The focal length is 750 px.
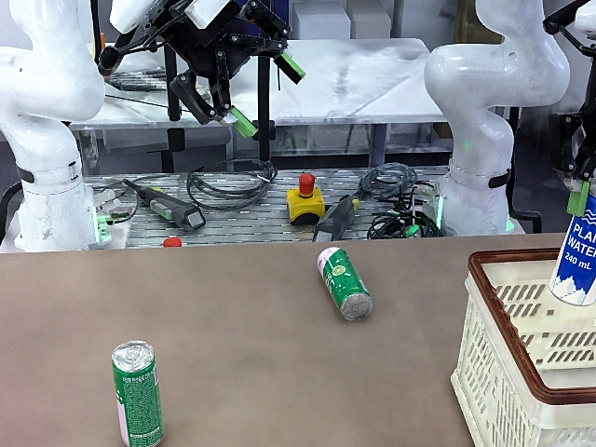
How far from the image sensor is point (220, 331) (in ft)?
3.667

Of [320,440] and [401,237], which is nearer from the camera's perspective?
[320,440]

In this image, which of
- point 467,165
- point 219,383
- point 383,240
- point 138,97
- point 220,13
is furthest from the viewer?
point 138,97

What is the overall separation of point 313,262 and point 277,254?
6.4 cm

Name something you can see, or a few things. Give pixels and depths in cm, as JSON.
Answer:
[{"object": "emergency stop button", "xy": [310, 202], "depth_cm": 158.2}]

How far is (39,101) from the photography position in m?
1.245

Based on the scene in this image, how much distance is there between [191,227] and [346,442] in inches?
28.92

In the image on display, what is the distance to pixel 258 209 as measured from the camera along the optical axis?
5.430ft

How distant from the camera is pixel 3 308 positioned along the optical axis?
3.792 ft

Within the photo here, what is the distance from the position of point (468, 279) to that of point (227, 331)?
37.6 centimetres

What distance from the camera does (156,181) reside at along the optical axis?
1762 millimetres

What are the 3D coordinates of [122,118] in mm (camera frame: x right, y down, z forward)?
(-423, -252, 1801)

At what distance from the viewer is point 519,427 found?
816 mm

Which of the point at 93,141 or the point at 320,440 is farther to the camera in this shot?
the point at 93,141

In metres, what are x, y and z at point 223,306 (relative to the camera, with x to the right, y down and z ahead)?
(-0.115, 0.130, 1.169)

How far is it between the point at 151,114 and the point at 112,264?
66.1 centimetres

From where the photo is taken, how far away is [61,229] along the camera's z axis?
139.9cm

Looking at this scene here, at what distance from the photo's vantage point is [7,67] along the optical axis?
4.120 ft
